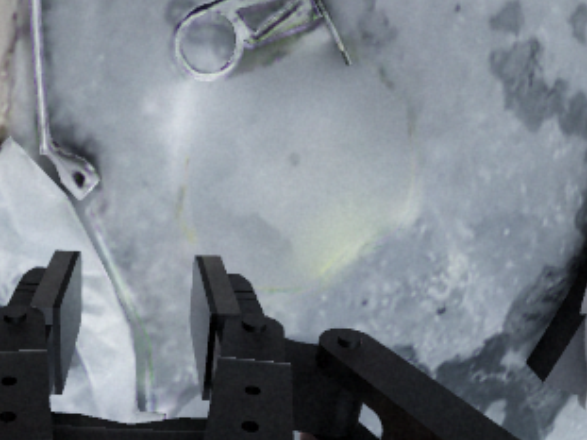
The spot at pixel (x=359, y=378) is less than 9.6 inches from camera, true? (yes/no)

yes

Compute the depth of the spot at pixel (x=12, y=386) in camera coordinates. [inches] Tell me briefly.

3.0 inches, roughly.

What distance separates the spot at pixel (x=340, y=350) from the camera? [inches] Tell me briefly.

It's 4.4 inches away.

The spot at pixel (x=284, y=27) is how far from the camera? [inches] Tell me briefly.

Depth: 10.6 inches.

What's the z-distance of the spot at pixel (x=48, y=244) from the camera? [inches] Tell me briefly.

The spot at pixel (x=48, y=244) sits about 10.7 inches away.

